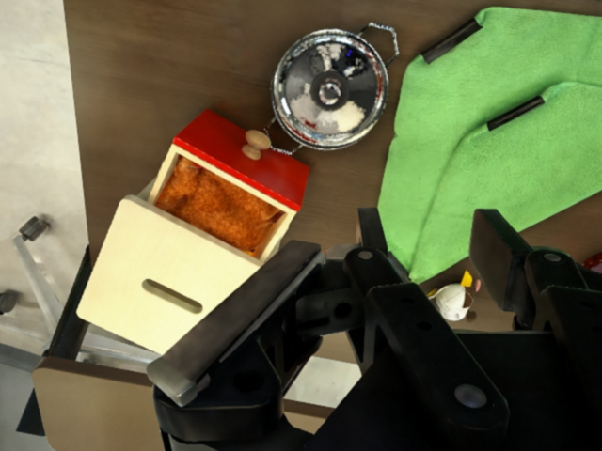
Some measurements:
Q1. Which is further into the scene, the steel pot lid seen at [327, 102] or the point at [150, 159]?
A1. The point at [150, 159]

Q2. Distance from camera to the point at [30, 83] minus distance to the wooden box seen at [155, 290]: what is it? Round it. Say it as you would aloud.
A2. Seventy-six centimetres

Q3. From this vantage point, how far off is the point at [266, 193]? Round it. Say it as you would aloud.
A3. Thirty-five centimetres

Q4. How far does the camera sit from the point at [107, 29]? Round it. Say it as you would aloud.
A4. Thirty-nine centimetres

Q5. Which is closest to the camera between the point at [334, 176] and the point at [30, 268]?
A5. The point at [334, 176]

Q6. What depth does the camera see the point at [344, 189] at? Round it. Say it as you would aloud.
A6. Forty-five centimetres

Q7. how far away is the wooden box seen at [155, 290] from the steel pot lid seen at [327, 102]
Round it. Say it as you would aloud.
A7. Twenty-three centimetres

